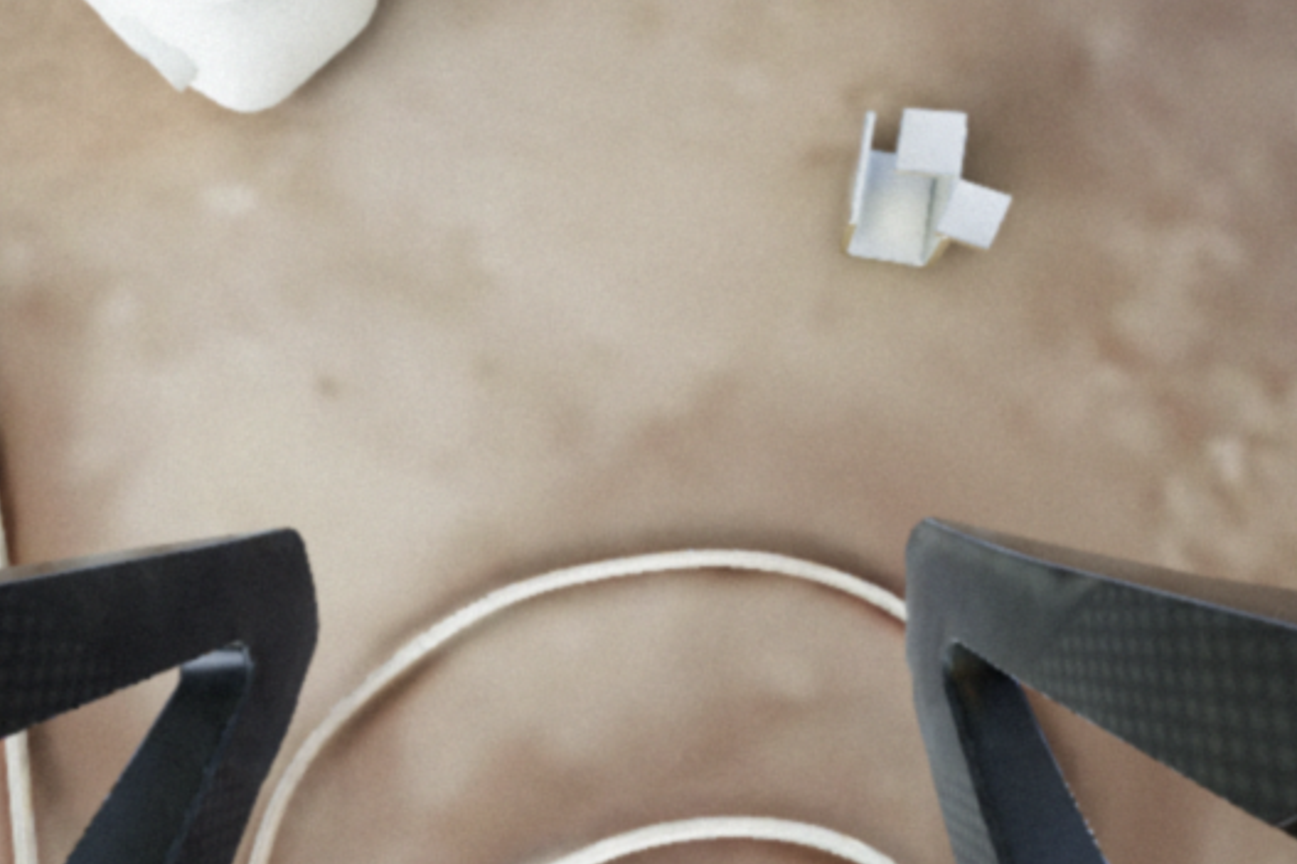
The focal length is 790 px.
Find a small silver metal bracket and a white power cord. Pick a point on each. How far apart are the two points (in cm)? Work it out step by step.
Small silver metal bracket: at (906, 203), depth ≈ 21.6 cm
White power cord: at (513, 592), depth ≈ 19.5 cm
Gap across the image ≈ 14.6 cm
Depth gap = 21.6 - 19.5 = 2.1 cm
Total distance = √(gap across the image² + depth gap²) = √(14.6² + 2.1²) = 14.8 cm
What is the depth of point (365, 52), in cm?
23.3
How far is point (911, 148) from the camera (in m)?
0.200
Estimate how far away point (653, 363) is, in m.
0.213
